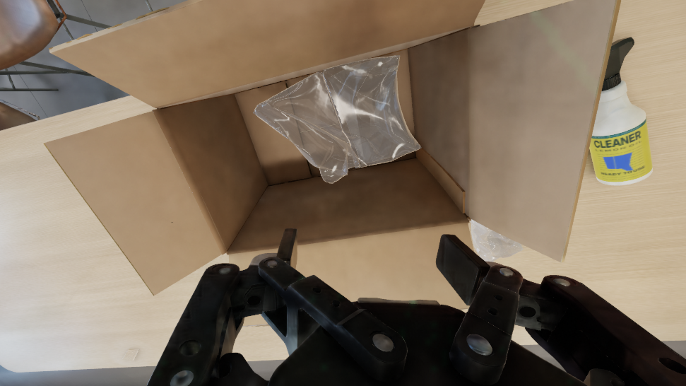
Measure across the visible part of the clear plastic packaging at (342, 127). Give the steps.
True span ≈ 16.8 cm
Endpoints: (321, 70), (358, 168)
Apparent span = √((358 - 321)² + (168 - 70)²) = 105 px
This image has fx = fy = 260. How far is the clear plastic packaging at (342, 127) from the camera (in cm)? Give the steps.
Depth = focal length × true span / apparent span = 260 × 16.8 / 105 = 41.6 cm
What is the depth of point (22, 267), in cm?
83.2
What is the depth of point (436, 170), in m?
0.42
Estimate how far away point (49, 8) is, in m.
0.72
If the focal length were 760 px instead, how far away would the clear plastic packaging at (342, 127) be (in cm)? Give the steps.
Depth = focal length × true span / apparent span = 760 × 16.8 / 105 = 121.6 cm
